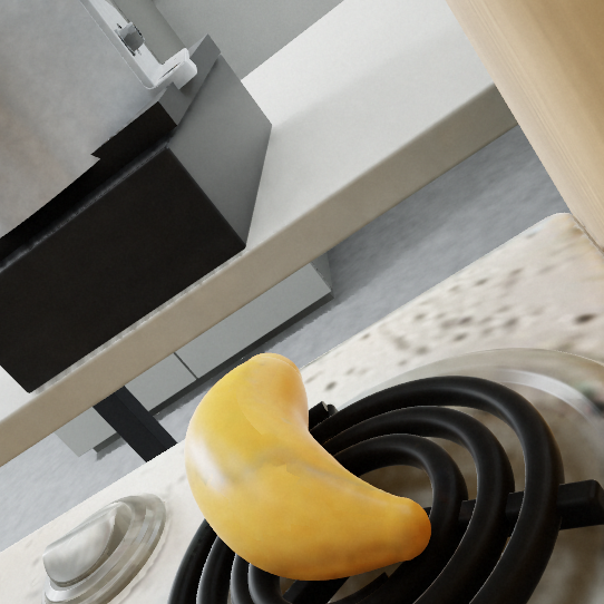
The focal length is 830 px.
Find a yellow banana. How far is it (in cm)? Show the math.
Position in the image: (259, 425)
Edges: (229, 547), (331, 456)
Size in pixels = sqrt((331 - 229)^2 + (547 - 456)^2) = 137 px
True size: about 2.7 cm
Depth = focal length * true size / size in pixels = 830 * 2.7 / 137 = 16.4 cm
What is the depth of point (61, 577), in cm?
25.9
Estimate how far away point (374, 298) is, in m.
2.086
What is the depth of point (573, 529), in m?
0.153
